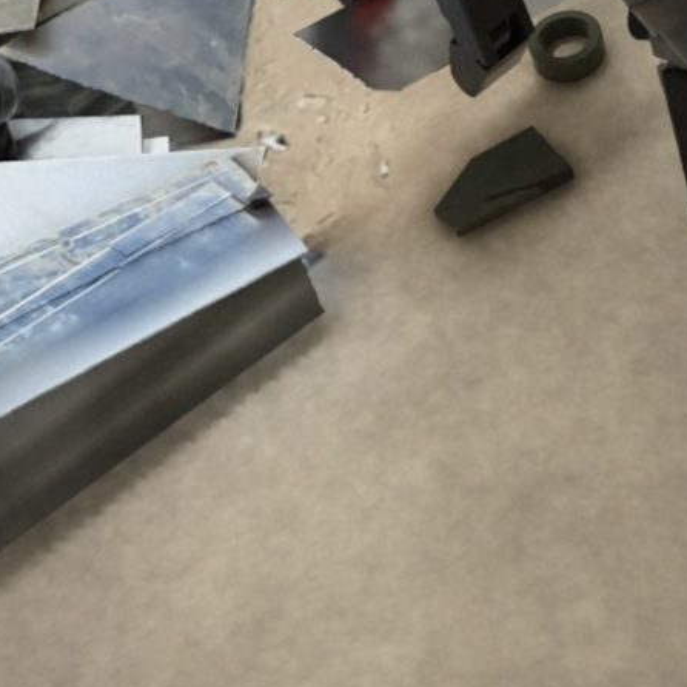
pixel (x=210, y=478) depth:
1.74 m
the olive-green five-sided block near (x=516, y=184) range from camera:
1.81 m
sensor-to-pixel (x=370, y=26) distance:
1.72 m
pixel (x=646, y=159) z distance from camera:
1.81 m
